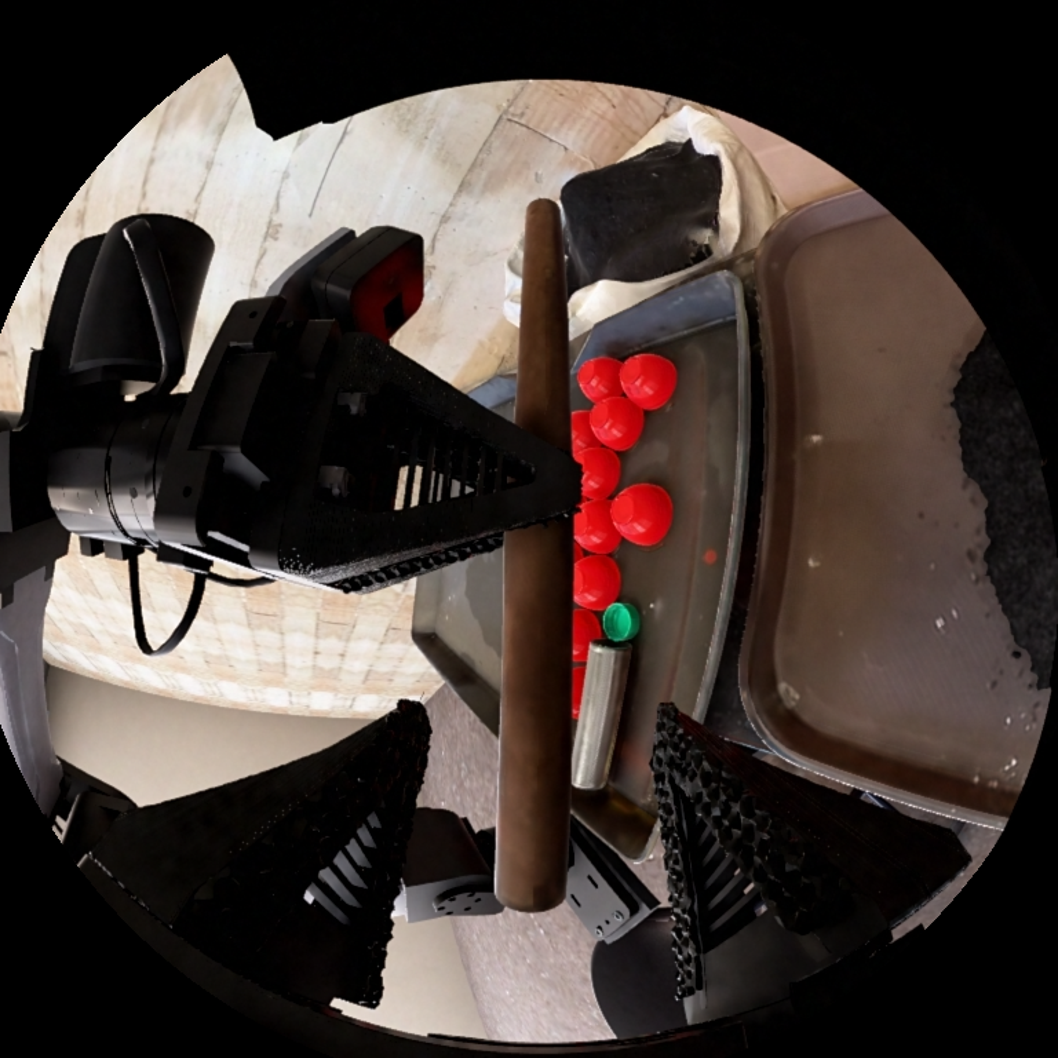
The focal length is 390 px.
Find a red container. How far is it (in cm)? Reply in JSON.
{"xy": [623, 418], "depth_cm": 26.2}
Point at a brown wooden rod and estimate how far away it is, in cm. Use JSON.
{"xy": [525, 730], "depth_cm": 9.6}
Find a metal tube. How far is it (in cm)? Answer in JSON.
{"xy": [605, 664], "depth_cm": 23.5}
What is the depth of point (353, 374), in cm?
8.6
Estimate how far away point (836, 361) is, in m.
0.145
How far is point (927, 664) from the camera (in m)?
0.095
